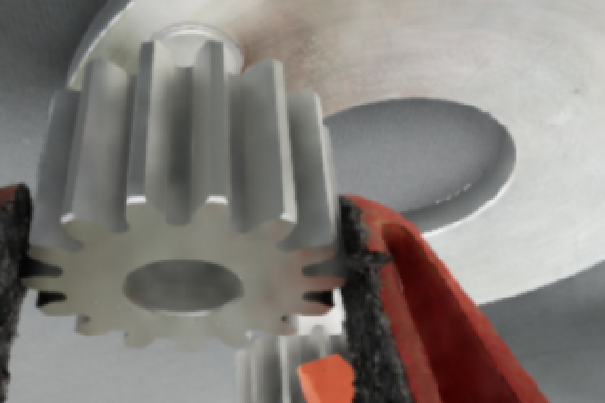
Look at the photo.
**Question:** Could you tell me the width of the metal gear at <238, 185>?
**Answer:** Roughly 1.5 inches.

**Question:** Estimate the camera's range to the metal gear at <238, 185>.
**Answer:** Its depth is about 3.3 inches.

